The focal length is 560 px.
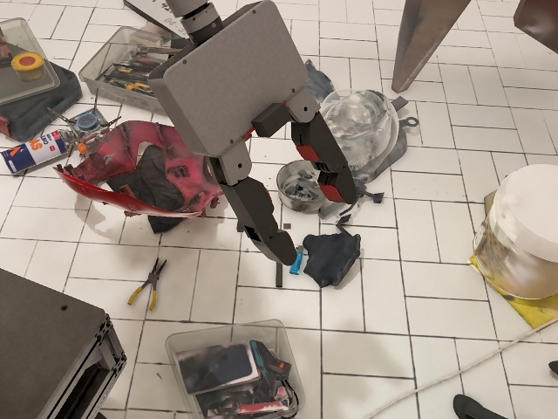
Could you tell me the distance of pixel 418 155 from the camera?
161.8cm

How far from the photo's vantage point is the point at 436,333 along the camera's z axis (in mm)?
1276

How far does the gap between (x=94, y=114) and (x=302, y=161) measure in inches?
23.66

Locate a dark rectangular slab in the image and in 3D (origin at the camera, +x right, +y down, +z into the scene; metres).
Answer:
(210, 373), at (-0.141, 0.338, 1.161)

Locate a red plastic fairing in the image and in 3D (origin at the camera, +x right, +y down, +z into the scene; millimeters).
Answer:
(180, 168), at (-265, -109, 1507)

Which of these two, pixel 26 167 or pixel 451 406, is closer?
pixel 451 406

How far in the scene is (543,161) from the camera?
63.96 inches

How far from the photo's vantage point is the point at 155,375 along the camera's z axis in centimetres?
118.7

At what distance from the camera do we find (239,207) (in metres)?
0.703

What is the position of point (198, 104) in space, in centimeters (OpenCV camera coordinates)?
(-9.0, -11.7, 62.7)

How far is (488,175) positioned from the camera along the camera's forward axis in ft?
5.195

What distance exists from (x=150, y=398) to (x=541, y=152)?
4.180 ft

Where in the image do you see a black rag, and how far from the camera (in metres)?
(330, 266), 1.342 metres

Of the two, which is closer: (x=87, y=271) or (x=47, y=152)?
(x=87, y=271)

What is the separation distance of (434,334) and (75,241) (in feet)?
2.908

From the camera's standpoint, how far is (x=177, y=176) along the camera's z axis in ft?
4.954

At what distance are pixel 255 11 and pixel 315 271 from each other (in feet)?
2.581

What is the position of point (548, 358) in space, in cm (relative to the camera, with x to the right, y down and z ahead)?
(60.0, 33.1, 125.0)

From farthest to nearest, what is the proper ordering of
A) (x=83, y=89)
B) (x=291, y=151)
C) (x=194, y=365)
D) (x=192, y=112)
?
(x=83, y=89) → (x=291, y=151) → (x=194, y=365) → (x=192, y=112)

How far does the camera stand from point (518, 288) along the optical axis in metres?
1.279
